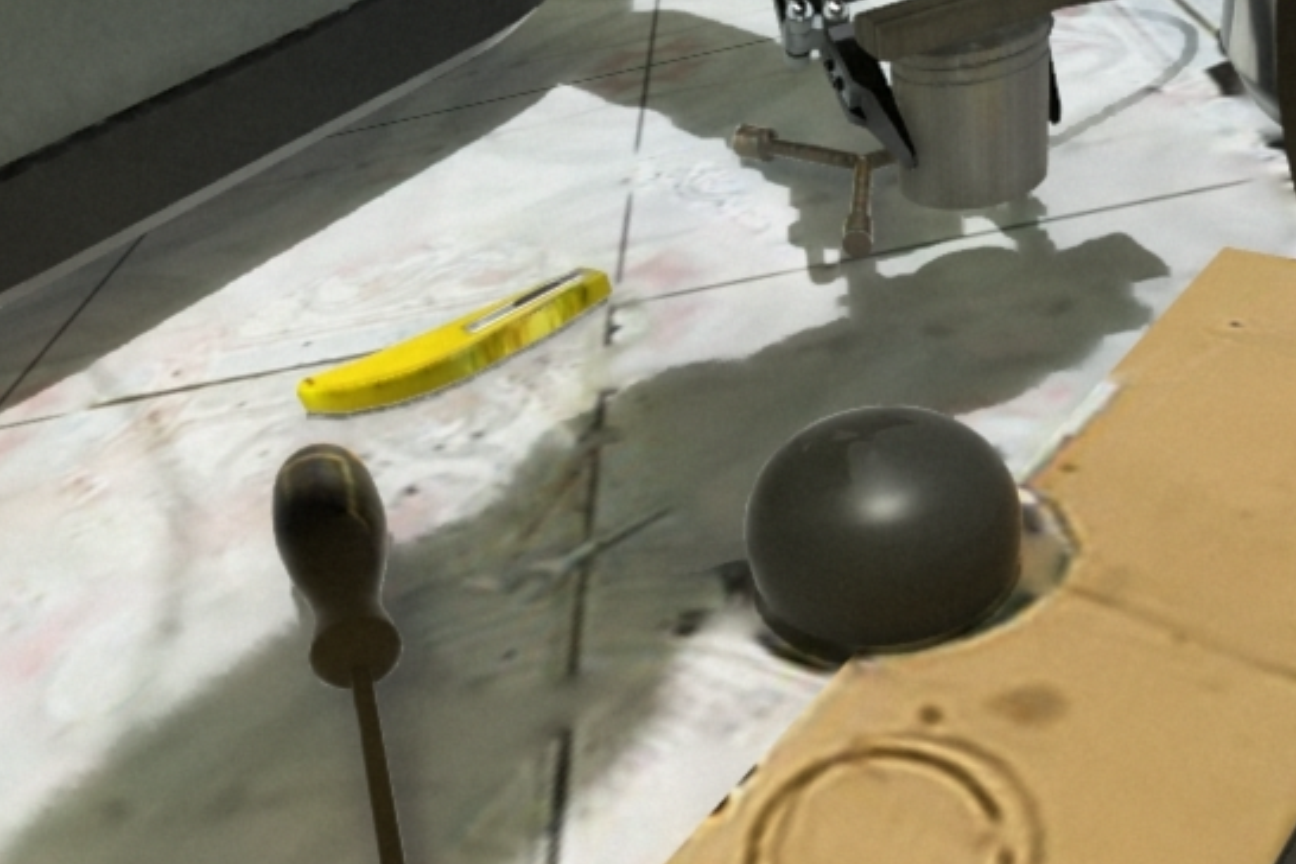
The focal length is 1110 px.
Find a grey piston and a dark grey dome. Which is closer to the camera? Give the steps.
Grey piston: at (960, 129), depth ~ 37.5 cm
Dark grey dome: at (896, 547), depth ~ 28.3 cm
Compare the depths: 28.3 < 37.5
Closer to the camera: dark grey dome
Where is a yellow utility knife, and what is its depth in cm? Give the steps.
Location: (516, 324)
Opposite edges: (306, 410), (609, 287)
Size in the image = sqrt((609 - 306)**2 + (410 - 287)**2) = 327 px
Real size ~ 13.6 cm
Distance = focal length * real size / size in the image = 1110 * 13.6 / 327 = 46.2 cm
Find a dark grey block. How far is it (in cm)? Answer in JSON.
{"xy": [884, 34], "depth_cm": 35.3}
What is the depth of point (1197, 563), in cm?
29.8
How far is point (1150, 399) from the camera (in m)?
0.35
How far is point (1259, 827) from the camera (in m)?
0.24
